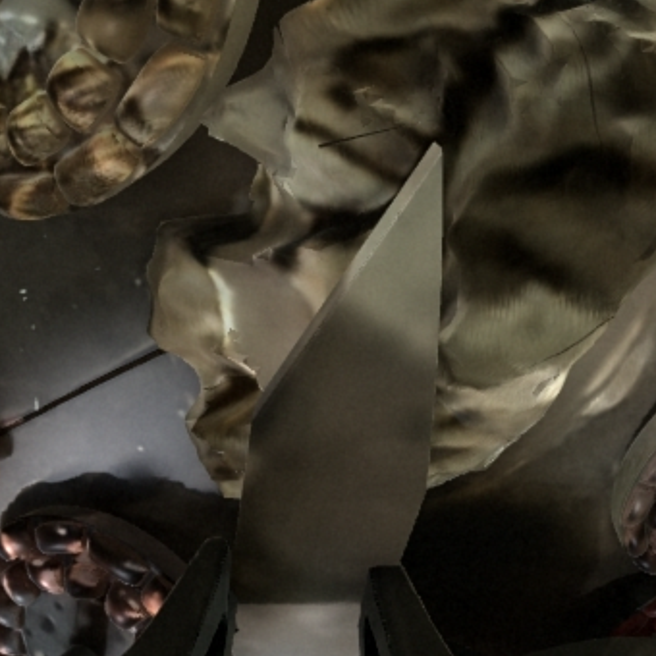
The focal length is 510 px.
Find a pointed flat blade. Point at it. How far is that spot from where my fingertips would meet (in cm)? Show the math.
Where the fingertips would meet: at (298, 559), depth ≈ 9.7 cm
Pointed flat blade: at (303, 535), depth ≈ 7.9 cm
Forward = object depth - fingertip depth = 7.9 - 9.7 = -1.8 cm
Right of the fingertips ≈ 0.1 cm
Down from the fingertips ≈ -1.2 cm
Distance = √(forward² + right² + down²) = √((-1.8)² + 0.1² + (-1.2)²) = 2.2 cm
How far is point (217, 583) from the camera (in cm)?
8.0
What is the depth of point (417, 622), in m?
0.069
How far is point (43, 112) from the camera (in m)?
0.111
